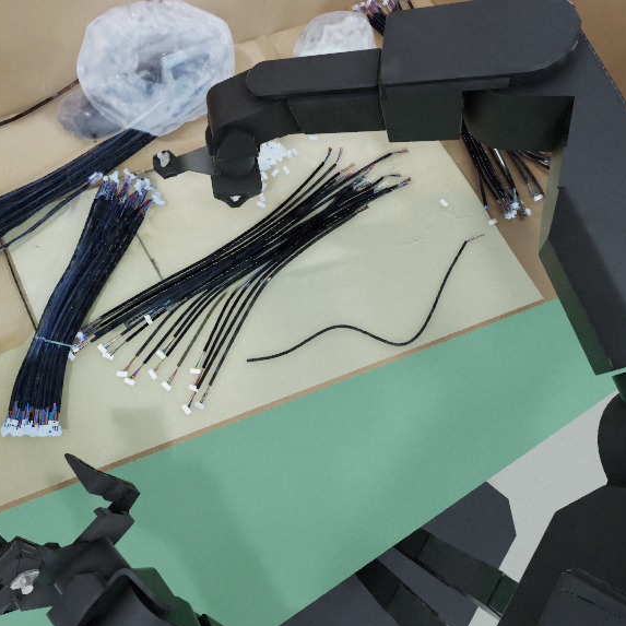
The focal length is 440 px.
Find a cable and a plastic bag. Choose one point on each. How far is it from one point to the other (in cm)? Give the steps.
Cable: at (293, 257), depth ~ 69.7 cm
Plastic bag: at (161, 68), depth ~ 64.7 cm
Difference across the image ~ 33.5 cm
Depth difference = 69.7 - 64.7 = 5.0 cm
Distance = sqrt(difference across the image**2 + depth difference**2) = sqrt(33.5**2 + 5.0**2) = 33.9 cm
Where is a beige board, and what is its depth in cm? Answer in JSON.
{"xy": [399, 276], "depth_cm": 72.0}
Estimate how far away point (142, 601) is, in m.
0.390
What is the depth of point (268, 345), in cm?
65.9
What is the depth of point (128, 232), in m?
0.645
